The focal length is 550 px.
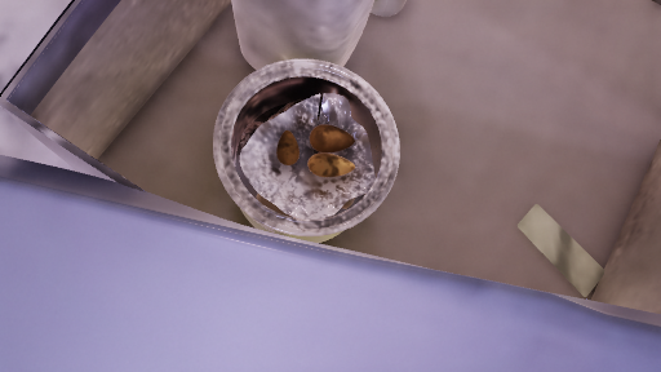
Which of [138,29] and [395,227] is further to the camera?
[395,227]

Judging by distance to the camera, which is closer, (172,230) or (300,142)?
(172,230)

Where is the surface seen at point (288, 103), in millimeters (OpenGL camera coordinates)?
(-22, 42, -284)

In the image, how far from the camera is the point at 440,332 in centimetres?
16.3

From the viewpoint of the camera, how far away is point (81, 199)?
157 mm

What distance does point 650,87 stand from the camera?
0.355 metres

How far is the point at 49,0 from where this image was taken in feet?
1.068

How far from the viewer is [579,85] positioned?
0.349 metres

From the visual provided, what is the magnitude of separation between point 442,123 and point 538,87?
0.070 metres

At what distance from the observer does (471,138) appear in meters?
0.330

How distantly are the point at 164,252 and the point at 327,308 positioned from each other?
50mm

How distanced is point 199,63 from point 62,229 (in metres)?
0.184

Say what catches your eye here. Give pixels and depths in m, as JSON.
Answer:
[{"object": "almond", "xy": [291, 153], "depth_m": 0.260}]

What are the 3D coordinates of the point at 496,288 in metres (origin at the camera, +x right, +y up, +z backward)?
(0.048, -0.030, -0.161)

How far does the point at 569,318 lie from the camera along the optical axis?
0.162 m

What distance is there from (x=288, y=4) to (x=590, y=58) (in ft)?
0.712

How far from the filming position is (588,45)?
14.11 inches

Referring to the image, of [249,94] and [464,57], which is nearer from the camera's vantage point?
[249,94]
